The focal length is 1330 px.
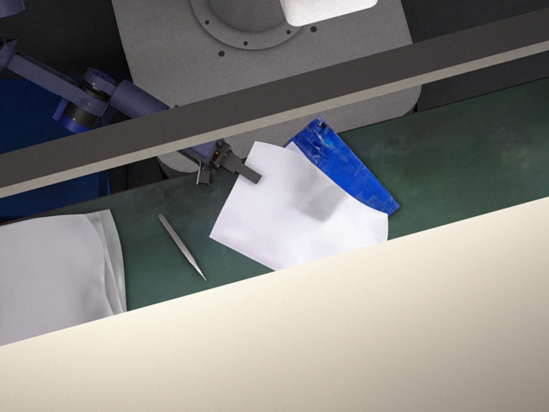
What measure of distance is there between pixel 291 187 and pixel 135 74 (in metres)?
0.663

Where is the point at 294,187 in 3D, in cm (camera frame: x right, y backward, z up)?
(3.1, -203.7, 2.8)

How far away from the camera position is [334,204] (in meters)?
2.028

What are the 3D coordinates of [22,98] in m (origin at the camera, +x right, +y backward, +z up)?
(-0.473, -2.491, 0.203)

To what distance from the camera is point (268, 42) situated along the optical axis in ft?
8.484

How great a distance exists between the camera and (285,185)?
6.687ft

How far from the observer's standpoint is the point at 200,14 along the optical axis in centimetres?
259.6

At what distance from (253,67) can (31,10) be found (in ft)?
2.069

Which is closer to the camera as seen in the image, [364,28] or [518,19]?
[518,19]

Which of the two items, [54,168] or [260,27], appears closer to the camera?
[54,168]

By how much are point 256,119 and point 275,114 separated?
2.0 centimetres

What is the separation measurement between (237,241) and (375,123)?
34.9 centimetres

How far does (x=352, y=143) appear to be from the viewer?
2205 millimetres

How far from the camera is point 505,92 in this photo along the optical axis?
2.220 m

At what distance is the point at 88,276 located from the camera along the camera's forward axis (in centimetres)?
214.7

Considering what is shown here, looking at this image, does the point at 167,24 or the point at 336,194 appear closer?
the point at 336,194

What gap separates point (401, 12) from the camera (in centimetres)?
260.7
